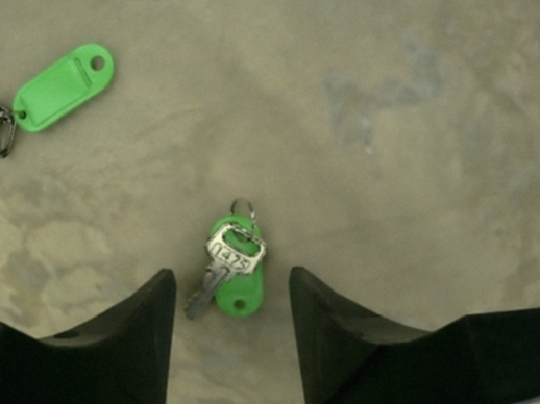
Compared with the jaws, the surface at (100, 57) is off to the left.
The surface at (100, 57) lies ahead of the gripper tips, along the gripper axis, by 5.4 cm.
